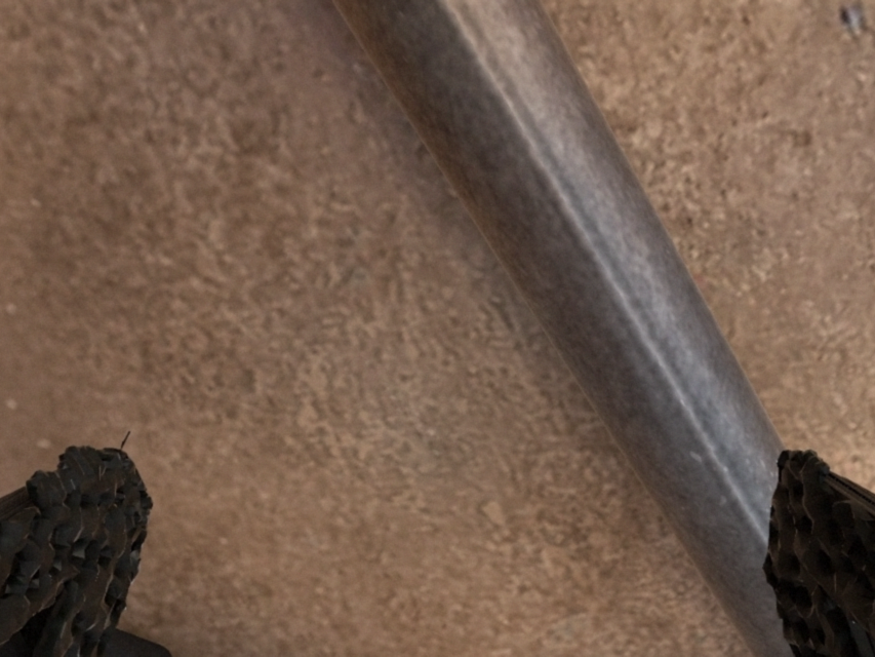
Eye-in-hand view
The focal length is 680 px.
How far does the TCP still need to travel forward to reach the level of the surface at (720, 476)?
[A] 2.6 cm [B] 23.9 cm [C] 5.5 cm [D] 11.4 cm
D
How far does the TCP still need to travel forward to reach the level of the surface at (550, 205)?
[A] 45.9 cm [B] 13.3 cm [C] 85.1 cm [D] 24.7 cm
B
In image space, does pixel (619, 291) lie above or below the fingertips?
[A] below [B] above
B
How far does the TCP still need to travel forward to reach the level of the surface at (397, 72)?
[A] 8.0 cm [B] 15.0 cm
B
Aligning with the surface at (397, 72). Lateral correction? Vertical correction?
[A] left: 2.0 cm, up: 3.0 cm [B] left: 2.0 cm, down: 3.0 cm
A
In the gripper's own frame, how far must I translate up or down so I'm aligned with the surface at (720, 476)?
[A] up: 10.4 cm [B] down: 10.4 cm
B
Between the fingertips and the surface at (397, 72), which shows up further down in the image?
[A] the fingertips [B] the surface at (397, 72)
A
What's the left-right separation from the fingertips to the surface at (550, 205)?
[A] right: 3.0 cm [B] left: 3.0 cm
A
